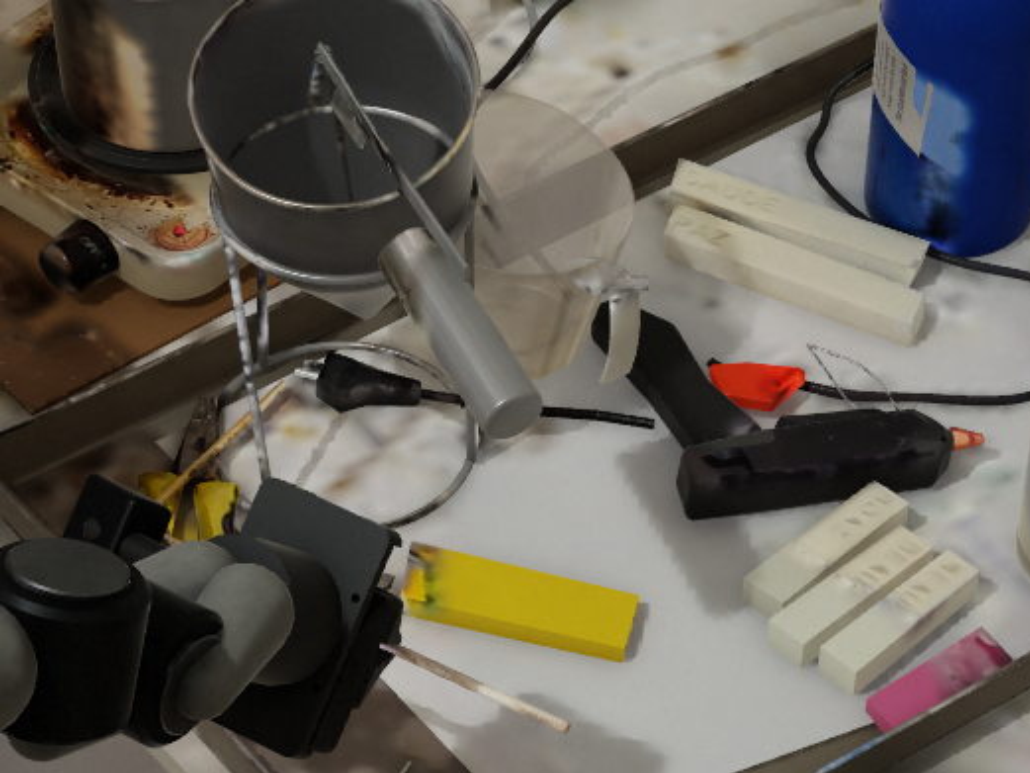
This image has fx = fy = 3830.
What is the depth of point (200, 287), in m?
1.960
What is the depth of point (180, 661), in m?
1.451
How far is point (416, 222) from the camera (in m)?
1.729
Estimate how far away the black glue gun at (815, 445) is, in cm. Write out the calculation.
Physical size ≈ 14.7 cm
Opposite edges: (656, 413), (944, 471)
Apparent size = √((944 - 656)² + (471 - 413)²) = 294 px
Distance from the camera = focal length · physical size / apparent size = 3830 · 14.7 / 294 = 191.5 cm
